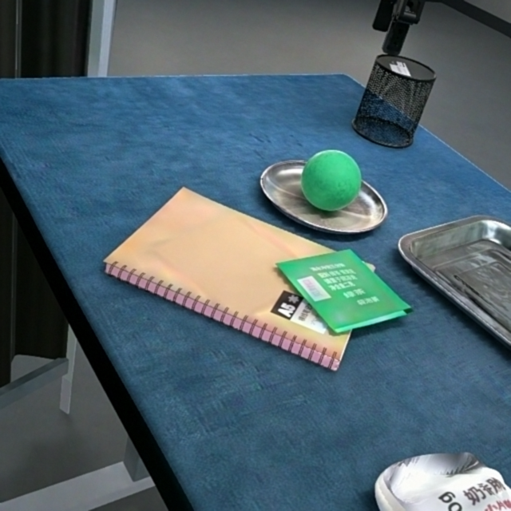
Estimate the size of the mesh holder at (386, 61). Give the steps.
Actual size ≈ 12.5 cm
Edge pixels: (378, 144), (408, 58)
Size in pixels = √((408 - 378)² + (144 - 58)²) = 91 px
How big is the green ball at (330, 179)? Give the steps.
Actual size ≈ 6.2 cm
Edge pixels: (330, 150), (330, 210)
Size in pixels = 210 - 150 = 60 px
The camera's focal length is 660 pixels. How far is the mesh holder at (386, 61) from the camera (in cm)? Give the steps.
Depth = focal length · actual size / size in pixels = 660 · 12.5 / 91 = 90.7 cm
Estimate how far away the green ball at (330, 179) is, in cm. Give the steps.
Depth = focal length · actual size / size in pixels = 660 · 6.2 / 60 = 68.2 cm
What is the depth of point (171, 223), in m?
0.597
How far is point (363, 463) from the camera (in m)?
0.442
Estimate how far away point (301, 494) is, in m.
0.412
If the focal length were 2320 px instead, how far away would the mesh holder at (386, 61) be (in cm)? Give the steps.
Depth = focal length · actual size / size in pixels = 2320 · 12.5 / 91 = 318.7 cm
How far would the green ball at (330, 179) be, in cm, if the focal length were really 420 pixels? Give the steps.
Depth = focal length · actual size / size in pixels = 420 · 6.2 / 60 = 43.4 cm
